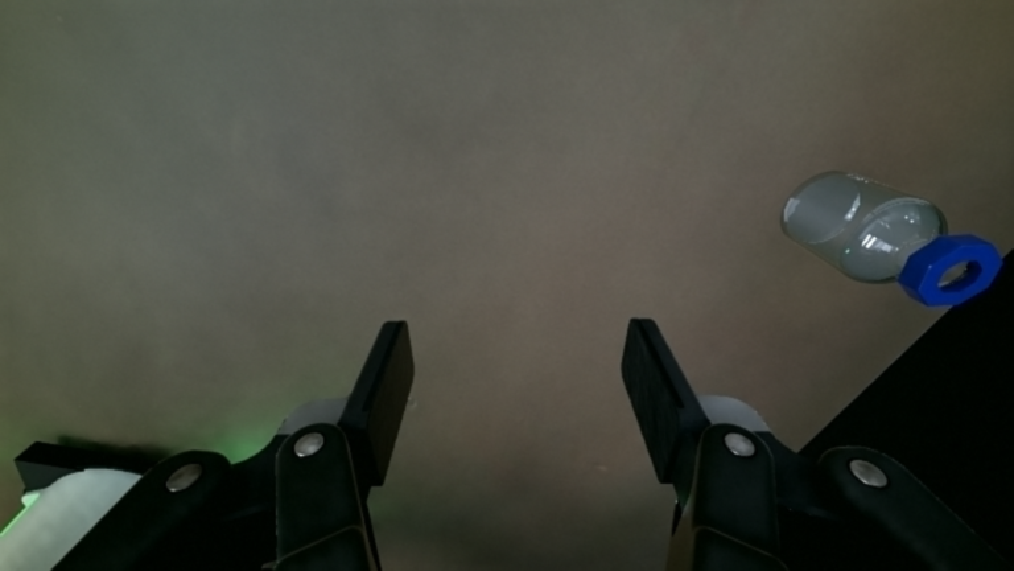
To fit around the glass bottle at pixel (927, 258), the fingers should spread 5 cm.
